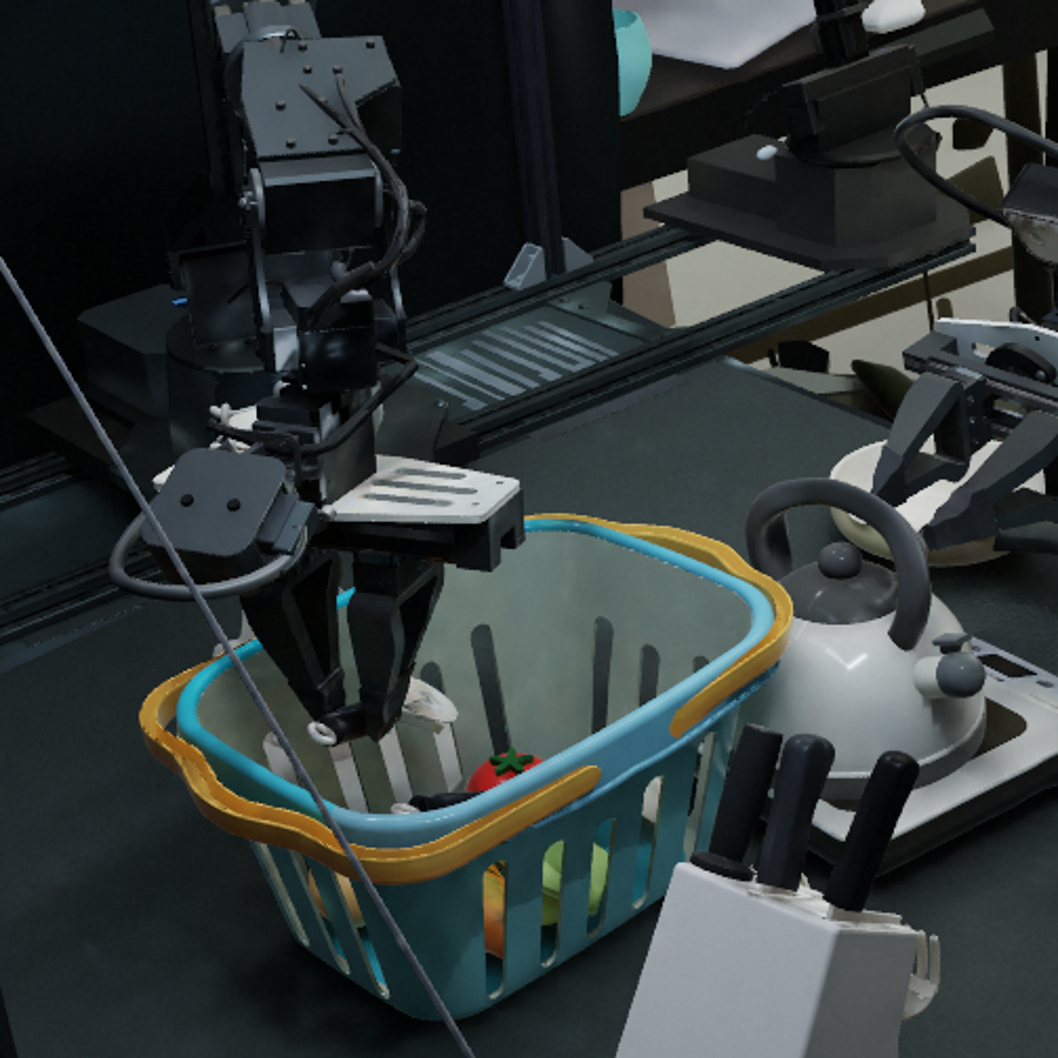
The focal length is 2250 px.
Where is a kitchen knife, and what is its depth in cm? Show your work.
Pixel: (787, 802)
Endpoints: (775, 893), (809, 734)
Apparent span = √((809 − 775)² + (893 − 734)²) = 163 px
Real span ≈ 5.7 cm
Depth = focal length × real span / apparent span = 2250 × 5.7 / 163 = 78.7 cm
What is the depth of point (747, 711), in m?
1.014
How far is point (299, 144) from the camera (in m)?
0.861
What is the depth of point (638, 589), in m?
1.045
